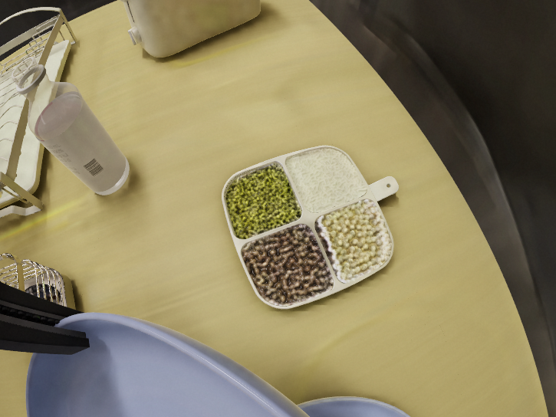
Of the metal wire basket at (x=64, y=283) and the bottle at (x=67, y=141), the one sitting further away is the metal wire basket.
Of the white divided dish at (x=307, y=217) and the point at (x=165, y=42), the one sitting further away is the point at (x=165, y=42).
Of the point at (x=490, y=258) and the point at (x=136, y=99), the one sitting further away is the point at (x=136, y=99).
Of the point at (x=315, y=333) and the point at (x=211, y=128), the one sitting further away is the point at (x=211, y=128).
Of the point at (x=393, y=290) and the point at (x=222, y=91), the one sitting further away is the point at (x=222, y=91).
In this image, the depth of the white dish rack at (x=0, y=178) is roughly 9 inches.
